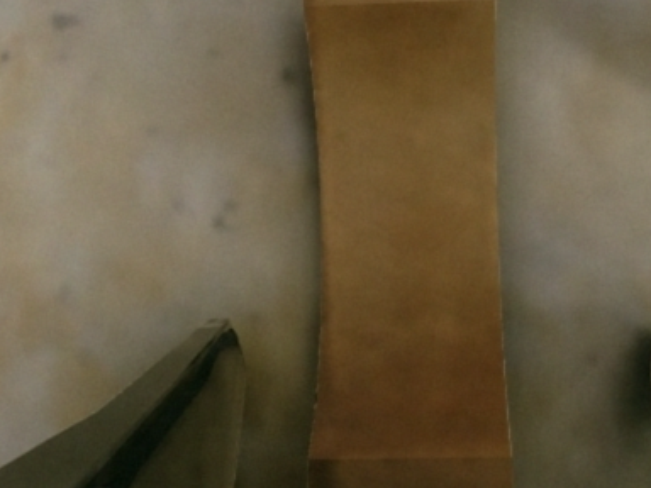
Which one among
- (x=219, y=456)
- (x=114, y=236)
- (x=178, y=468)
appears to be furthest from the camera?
(x=114, y=236)

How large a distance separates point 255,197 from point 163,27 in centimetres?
3.1

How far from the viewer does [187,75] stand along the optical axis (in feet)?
0.535

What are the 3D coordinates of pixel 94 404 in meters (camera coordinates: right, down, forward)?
(-0.035, 0.024, 0.160)

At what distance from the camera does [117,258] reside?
0.162 meters

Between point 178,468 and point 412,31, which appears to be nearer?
point 178,468

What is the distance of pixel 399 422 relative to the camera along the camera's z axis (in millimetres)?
135

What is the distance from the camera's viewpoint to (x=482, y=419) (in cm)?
13.4

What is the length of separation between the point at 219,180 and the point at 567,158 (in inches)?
2.11

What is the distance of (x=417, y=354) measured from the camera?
142mm

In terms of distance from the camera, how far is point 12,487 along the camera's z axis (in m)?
0.093

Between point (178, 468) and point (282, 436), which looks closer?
point (178, 468)

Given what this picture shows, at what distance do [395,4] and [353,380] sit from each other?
5.1cm

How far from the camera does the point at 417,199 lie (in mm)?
148

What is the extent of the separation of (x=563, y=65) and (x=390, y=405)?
0.195ft

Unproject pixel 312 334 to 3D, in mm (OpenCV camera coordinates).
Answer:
(-2, 14, 157)

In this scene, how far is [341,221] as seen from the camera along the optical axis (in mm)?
150

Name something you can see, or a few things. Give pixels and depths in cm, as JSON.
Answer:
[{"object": "brown wooden block", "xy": [402, 363], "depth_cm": 14.2}]
